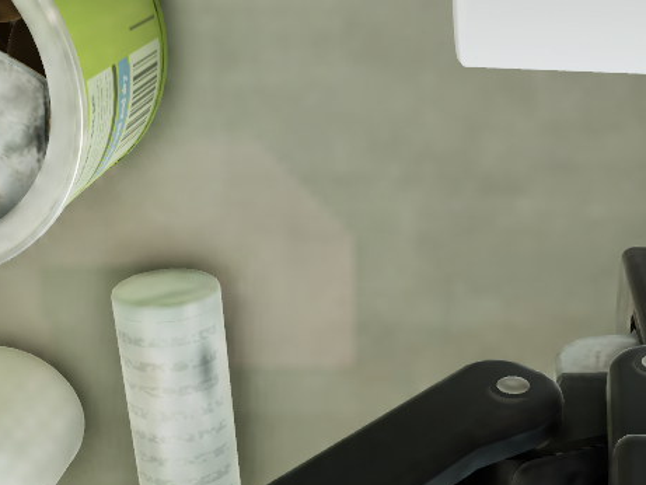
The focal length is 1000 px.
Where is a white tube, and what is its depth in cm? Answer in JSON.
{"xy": [149, 330], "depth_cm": 26.0}
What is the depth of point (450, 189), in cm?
27.0
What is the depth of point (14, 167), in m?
0.23
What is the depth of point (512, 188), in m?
0.27
